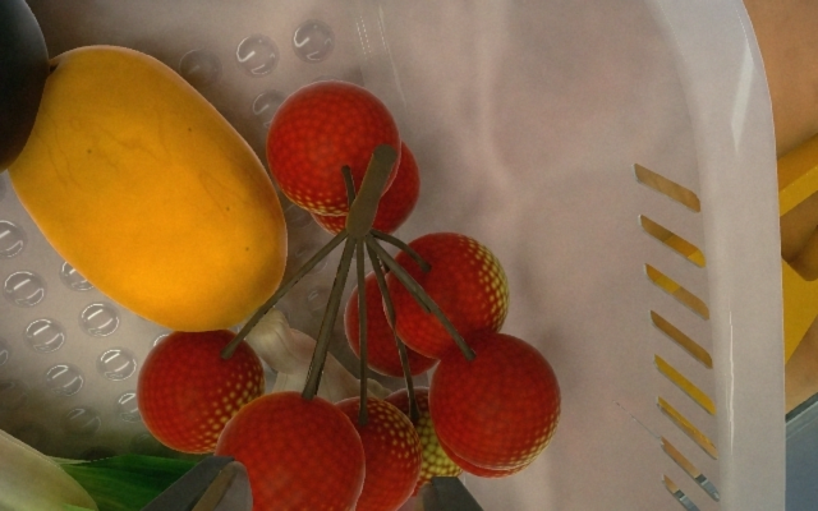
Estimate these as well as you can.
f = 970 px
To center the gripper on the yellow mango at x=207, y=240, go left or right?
Left.
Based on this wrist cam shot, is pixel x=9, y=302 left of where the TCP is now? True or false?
True.
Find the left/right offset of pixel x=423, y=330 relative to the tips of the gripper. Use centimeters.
1.4 cm right.
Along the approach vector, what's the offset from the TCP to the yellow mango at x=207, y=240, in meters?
0.107 m.
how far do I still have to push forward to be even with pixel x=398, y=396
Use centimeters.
12.6 cm.
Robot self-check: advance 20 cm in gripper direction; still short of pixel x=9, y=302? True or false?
False.
